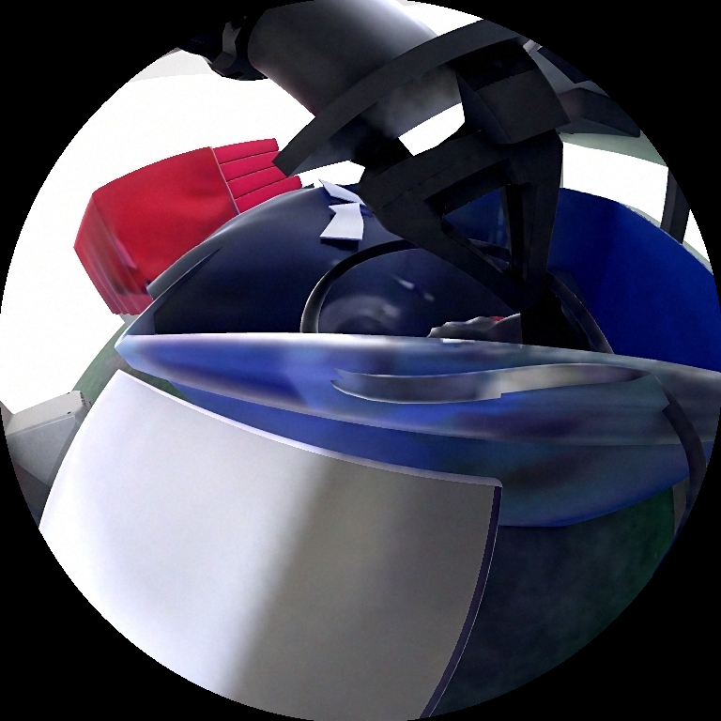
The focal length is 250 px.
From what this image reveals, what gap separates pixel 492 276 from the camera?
0.288 feet

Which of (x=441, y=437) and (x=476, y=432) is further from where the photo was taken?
(x=441, y=437)

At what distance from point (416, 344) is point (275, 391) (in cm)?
5.3

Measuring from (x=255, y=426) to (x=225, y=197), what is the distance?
133.5 cm

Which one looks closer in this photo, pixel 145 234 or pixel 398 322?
pixel 398 322

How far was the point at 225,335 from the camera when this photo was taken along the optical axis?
10.0cm

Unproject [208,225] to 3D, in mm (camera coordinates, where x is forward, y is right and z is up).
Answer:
(924, -726, 645)

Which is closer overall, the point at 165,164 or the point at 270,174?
the point at 165,164

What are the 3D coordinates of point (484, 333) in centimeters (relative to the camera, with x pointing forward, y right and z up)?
(14.5, 7.9, 1.7)

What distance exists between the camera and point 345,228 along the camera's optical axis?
0.263 m

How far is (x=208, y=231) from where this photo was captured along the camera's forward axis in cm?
93.4

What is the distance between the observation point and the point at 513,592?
0.234 metres

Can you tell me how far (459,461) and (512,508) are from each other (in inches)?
6.36

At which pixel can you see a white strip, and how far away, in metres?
(345,223), 0.272 metres

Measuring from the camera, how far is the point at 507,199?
7.6 cm

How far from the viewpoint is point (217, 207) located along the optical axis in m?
0.941

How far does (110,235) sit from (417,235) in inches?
44.59

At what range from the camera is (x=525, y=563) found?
0.866ft
